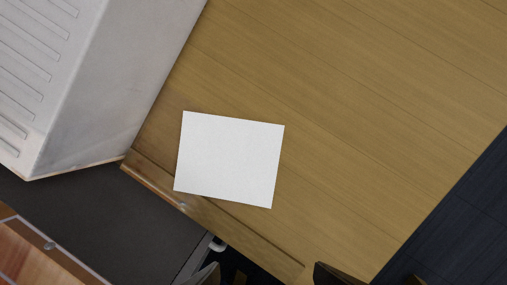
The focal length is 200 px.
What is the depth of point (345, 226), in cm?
27.1
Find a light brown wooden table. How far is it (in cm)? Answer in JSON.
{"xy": [277, 258], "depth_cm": 28.2}
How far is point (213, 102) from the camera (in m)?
0.279
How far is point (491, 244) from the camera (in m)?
0.653
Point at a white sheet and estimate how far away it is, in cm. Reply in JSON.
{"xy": [241, 151], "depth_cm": 27.8}
